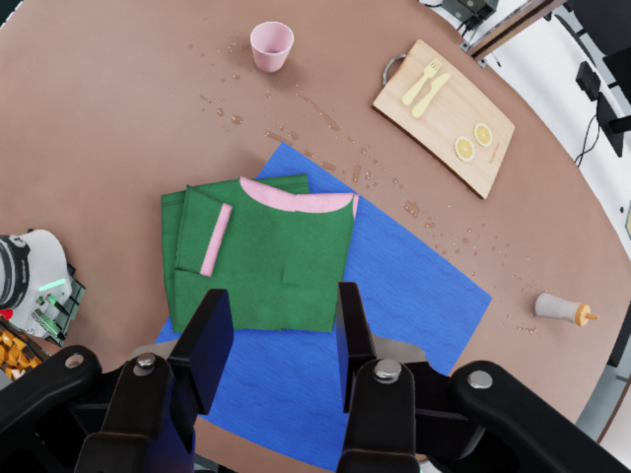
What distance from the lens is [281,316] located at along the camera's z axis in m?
0.434

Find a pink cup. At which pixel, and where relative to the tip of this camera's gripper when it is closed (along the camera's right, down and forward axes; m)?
(278,36), offset (-0.059, -0.405, 0.403)

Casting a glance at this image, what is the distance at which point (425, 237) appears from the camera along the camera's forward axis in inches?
24.20

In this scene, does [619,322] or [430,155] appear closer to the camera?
[430,155]

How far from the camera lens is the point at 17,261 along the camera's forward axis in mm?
327

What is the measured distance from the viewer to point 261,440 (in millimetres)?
447

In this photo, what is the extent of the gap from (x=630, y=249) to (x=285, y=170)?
1.428m

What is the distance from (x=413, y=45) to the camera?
59.9cm

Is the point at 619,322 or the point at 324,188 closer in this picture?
the point at 324,188

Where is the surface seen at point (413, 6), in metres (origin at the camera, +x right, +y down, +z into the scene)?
(0.250, -0.588, 0.615)

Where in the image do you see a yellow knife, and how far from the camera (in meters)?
[434,90], 0.596 meters

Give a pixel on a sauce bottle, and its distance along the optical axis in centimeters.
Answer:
(550, 307), 62.9 centimeters

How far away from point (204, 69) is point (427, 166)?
1.634 ft

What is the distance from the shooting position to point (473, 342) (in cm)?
64.5

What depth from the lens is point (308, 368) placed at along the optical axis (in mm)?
461

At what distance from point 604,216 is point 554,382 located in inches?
23.88

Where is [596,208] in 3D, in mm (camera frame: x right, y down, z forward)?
(965, -96, 754)

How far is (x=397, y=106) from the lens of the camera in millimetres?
585

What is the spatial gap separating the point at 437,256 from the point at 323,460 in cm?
42.5

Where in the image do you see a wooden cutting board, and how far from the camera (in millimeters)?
(441, 134), 604 millimeters

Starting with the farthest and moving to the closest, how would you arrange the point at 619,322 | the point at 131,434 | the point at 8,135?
the point at 619,322, the point at 8,135, the point at 131,434
